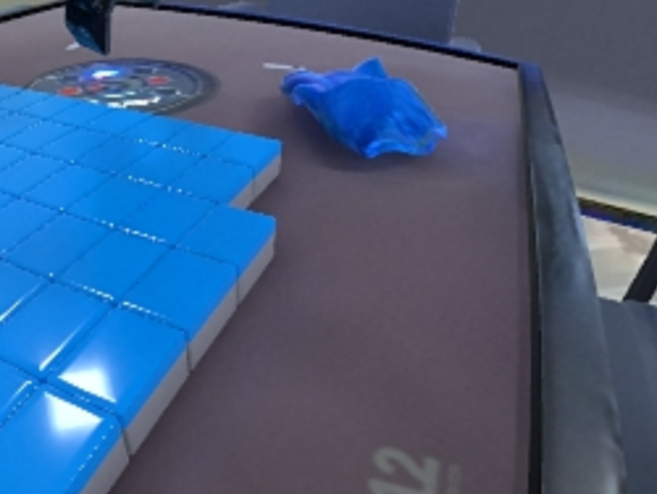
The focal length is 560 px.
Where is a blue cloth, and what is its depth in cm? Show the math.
Pixel: (403, 111)
Opposite edges: (336, 140), (390, 79)
Size in pixels = √((390 - 336)² + (140 - 79)²) = 81 px
Physical size ≈ 6.6 cm
Depth = focal length × physical size / size in pixels = 560 × 6.6 / 81 = 45.6 cm
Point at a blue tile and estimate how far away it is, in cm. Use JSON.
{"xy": [140, 353], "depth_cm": 20.0}
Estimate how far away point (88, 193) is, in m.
0.300
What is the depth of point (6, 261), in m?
0.233
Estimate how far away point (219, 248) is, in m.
0.272
